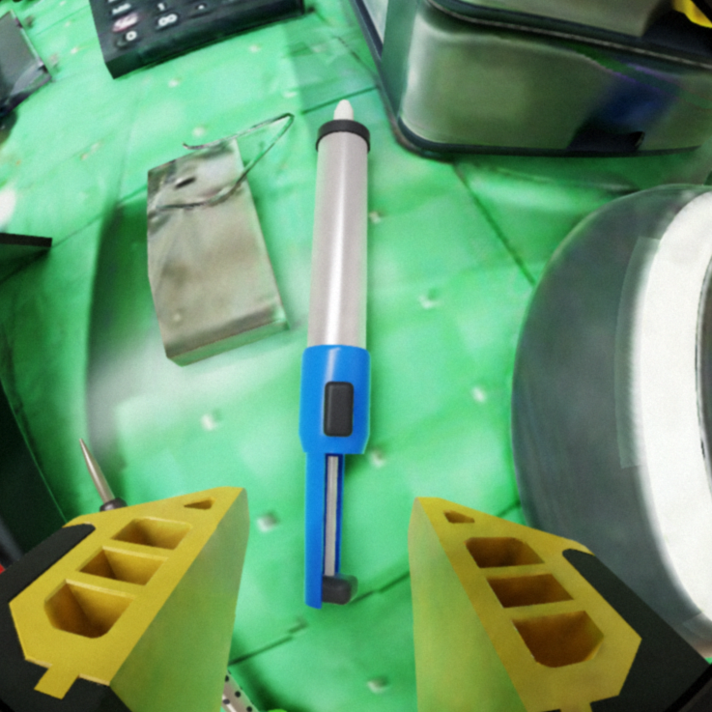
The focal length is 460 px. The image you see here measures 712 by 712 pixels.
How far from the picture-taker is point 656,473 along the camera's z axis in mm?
103

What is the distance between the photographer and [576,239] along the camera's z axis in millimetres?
157

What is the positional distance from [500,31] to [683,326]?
10.8cm

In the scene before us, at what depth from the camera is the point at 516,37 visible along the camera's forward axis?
121 mm

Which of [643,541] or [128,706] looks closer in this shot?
[128,706]

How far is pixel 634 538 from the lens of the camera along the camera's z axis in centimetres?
10.8

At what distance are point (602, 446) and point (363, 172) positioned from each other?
12.7 cm

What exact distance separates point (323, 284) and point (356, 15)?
17.2 cm

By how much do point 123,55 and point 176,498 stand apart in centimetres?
22.9

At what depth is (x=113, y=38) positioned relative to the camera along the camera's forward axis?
7.22 inches

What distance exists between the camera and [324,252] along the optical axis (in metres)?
0.154

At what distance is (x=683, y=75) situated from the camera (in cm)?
13.1

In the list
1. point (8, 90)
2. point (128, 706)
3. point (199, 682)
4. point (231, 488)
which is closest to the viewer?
point (128, 706)

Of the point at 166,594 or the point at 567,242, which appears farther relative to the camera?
the point at 567,242

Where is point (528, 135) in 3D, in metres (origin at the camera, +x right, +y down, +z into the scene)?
(0.076, -0.096, 0.175)

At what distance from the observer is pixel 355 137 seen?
16.5 cm

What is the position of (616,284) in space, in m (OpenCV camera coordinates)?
(0.081, -0.022, 0.126)
